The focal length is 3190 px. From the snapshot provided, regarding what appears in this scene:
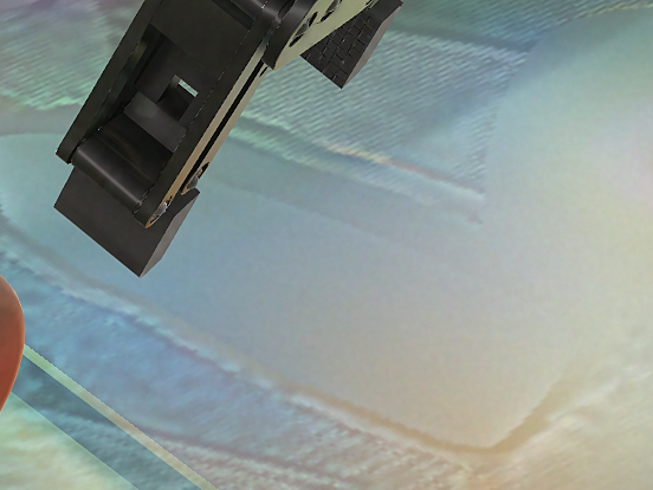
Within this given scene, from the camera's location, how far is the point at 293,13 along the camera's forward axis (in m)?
0.444

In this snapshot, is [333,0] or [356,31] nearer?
[333,0]

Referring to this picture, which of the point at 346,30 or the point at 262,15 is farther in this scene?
the point at 346,30

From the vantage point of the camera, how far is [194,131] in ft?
1.521

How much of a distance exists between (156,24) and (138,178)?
0.027 meters

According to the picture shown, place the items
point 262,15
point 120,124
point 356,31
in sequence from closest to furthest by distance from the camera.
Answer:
point 262,15 < point 120,124 < point 356,31

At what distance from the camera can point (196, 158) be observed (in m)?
0.472

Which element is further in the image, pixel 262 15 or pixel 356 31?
pixel 356 31

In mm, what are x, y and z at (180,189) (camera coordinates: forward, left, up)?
(482, 22, 8)

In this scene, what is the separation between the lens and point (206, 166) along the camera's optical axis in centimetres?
48.6

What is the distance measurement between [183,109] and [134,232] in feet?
0.082

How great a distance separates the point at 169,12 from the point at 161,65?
0.88 inches

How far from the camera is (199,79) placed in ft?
1.561

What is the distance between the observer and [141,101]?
0.483 metres

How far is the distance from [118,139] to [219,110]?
0.024 meters

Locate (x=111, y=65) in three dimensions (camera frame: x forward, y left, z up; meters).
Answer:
(0.465, 0.031, 0.026)

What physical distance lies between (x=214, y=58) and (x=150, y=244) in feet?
0.165

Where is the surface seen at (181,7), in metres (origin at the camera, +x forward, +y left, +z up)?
(0.455, 0.021, 0.034)

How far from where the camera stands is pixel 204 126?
462mm

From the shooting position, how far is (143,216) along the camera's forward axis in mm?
474

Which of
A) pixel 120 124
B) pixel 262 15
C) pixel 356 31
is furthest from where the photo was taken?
pixel 356 31

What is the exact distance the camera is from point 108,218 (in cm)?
49.9

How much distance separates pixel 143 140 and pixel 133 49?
23mm
